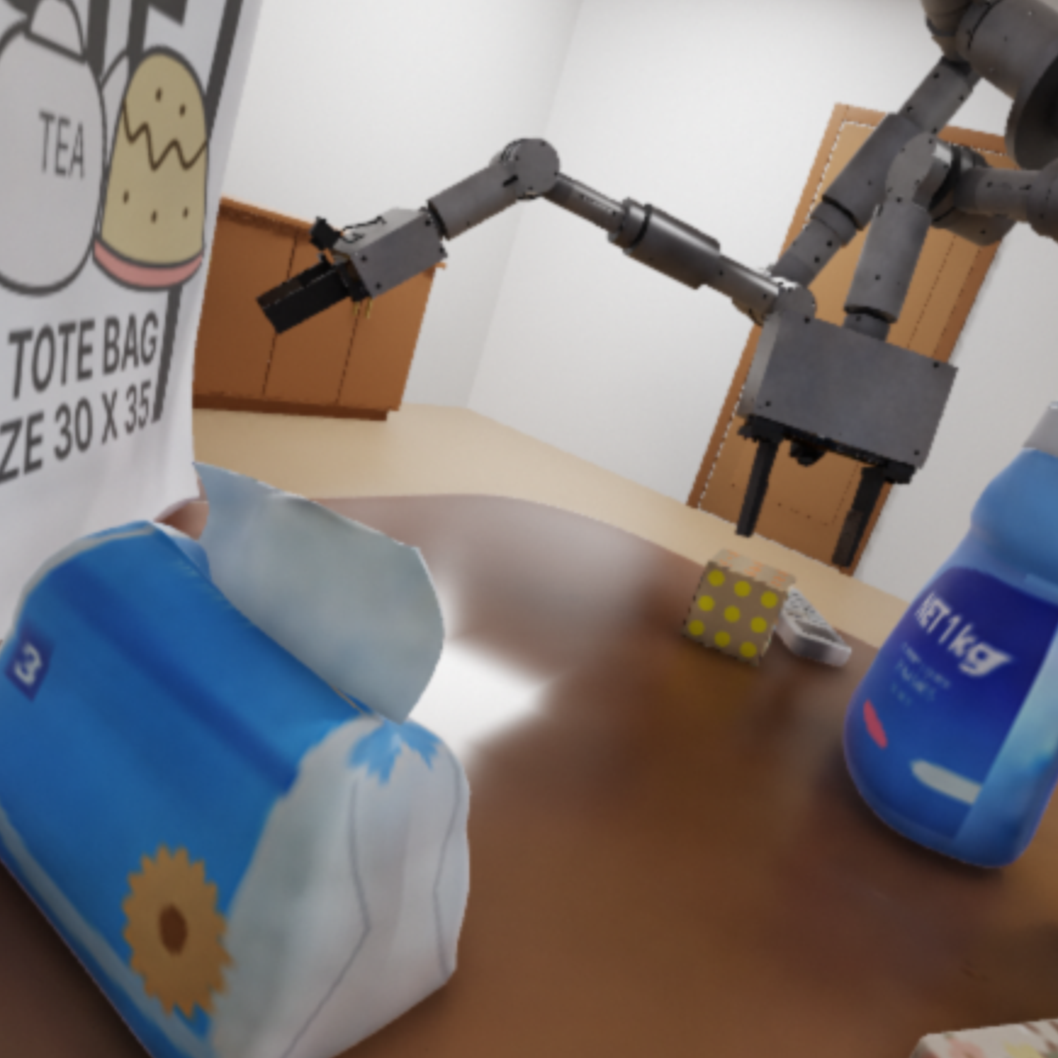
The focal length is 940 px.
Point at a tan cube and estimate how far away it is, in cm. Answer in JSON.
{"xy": [743, 616], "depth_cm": 60.7}
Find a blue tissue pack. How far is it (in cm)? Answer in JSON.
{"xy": [161, 835], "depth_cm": 22.2}
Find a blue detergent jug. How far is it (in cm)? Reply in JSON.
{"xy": [957, 733], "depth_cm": 42.3}
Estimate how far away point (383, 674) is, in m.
0.23
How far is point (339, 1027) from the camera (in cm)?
22.5
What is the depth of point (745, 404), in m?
0.74
